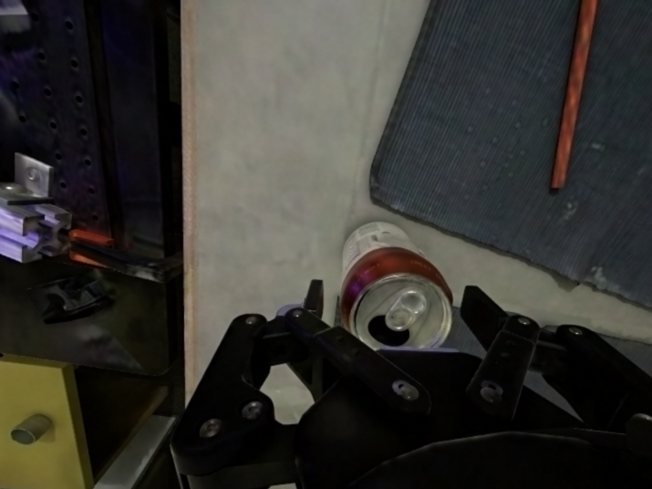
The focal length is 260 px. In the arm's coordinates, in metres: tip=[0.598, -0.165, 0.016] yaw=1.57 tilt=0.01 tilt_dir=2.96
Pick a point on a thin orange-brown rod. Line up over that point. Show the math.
Thin orange-brown rod: at (585, 27)
Going straight down, the gripper lands at: (378, 253)
Error right in the picture ≈ 0.135 m
Error up in the picture ≈ 0.174 m
Picture right, in the arm's axes = (cos(yaw), sin(yaw)) = (cos(1.57), sin(1.57)) = (0.001, 1.000)
Picture up, in the arm's axes = (-sin(yaw), cos(yaw)) = (-1.000, 0.001)
Move = error right · picture right + error up · picture up = 0.135 · (0.001, 1.000) + 0.174 · (-1.000, 0.001) = (-0.174, 0.135) m
New position = tip + move = (0.598, -0.165) + (-0.174, 0.135) = (0.424, -0.030) m
Distance to move = √((-0.174)² + 0.135²) = 0.220 m
Lined up to begin with (within 0.02 m)? 0.220 ≥ 0.02, so no
